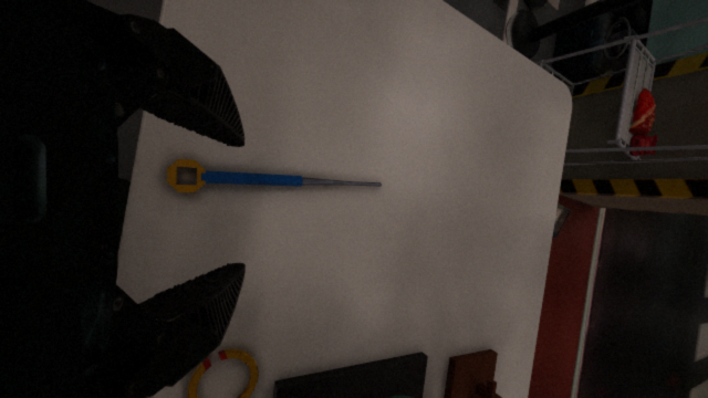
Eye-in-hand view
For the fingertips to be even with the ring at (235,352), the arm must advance 2 inches.
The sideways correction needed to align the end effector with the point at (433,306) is 6 inches to the right.
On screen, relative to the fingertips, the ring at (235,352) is lower.
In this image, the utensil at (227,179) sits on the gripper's left.
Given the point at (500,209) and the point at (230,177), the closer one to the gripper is the point at (230,177).
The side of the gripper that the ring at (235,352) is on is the left.
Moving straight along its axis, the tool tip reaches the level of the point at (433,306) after 8 inches.
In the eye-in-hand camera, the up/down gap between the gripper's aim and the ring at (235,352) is 5 inches down.
